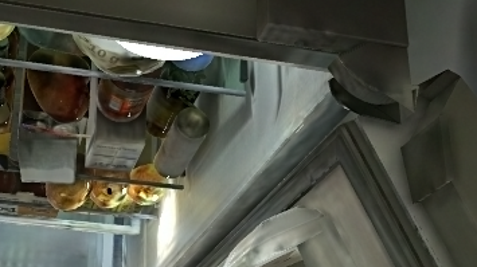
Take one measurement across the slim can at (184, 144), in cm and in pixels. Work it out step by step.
Physical span ≈ 5.3 cm
Edges: (166, 135), (195, 151)
Span in the image = sqrt((195 - 166)^2 + (151 - 135)^2) = 33 px
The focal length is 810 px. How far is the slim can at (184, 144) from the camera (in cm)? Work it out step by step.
Depth = focal length * physical span / span in the image = 810 * 5.3 / 33 = 130.1 cm
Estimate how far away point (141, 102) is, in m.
1.235
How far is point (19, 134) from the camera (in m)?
1.355
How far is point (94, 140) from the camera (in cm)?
126.9
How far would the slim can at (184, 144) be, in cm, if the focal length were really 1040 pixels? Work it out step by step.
Depth = focal length * physical span / span in the image = 1040 * 5.3 / 33 = 167.0 cm
